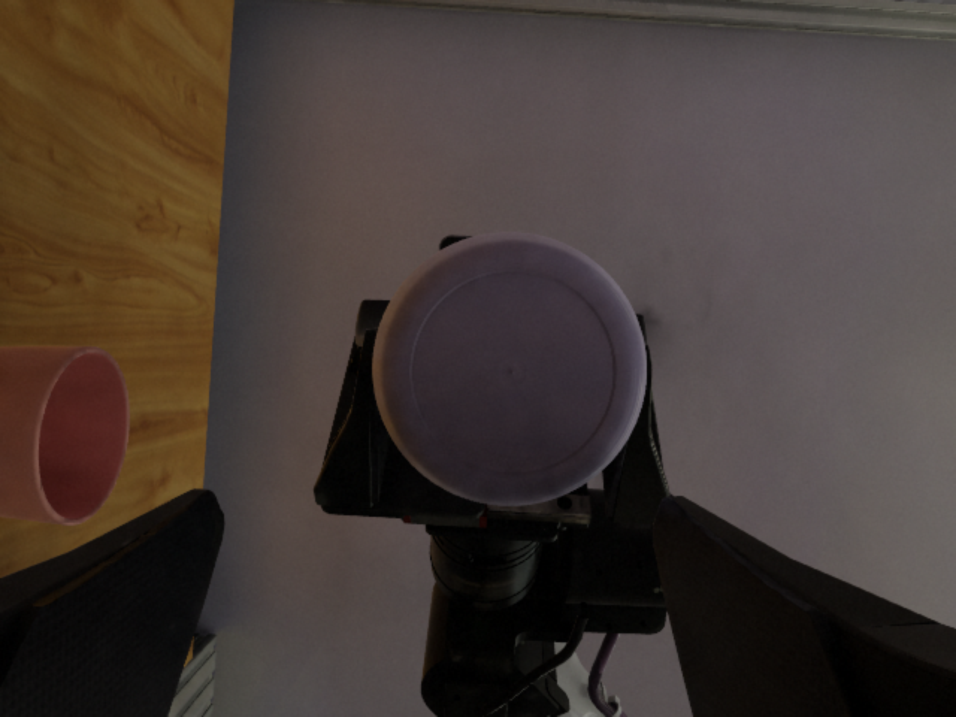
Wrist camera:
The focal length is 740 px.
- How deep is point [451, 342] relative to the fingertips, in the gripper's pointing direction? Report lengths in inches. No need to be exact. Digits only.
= 1
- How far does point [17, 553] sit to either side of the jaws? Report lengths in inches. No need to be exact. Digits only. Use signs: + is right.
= -11
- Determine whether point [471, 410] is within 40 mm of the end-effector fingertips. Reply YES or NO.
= YES
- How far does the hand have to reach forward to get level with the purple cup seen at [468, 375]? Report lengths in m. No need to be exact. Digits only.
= 0.02
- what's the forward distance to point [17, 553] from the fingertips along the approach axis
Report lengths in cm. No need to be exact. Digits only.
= 16
